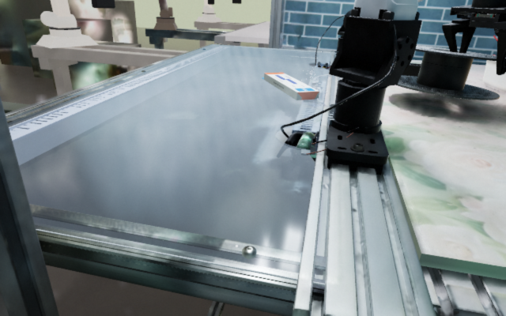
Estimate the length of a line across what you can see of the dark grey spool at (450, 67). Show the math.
Actual size ~ 7.0 cm
Endpoints: (447, 96), (453, 52)
Size in the image = sqrt((453 - 447)**2 + (96 - 52)**2) = 44 px
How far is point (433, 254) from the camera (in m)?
0.273
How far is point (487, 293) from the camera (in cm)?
26.2
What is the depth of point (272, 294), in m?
0.258
